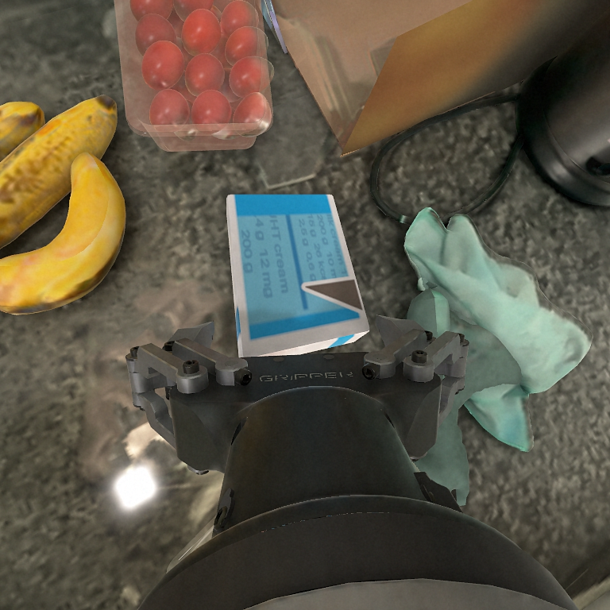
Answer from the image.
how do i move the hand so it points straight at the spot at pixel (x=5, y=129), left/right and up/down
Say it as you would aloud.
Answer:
Left seven inches, up five inches.
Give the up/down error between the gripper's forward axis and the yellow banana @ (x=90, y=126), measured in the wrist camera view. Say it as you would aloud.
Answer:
Up five inches.
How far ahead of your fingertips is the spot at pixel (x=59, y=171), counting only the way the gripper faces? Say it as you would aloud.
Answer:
One inch.
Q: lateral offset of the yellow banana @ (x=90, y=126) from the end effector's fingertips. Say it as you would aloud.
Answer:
Left five inches.
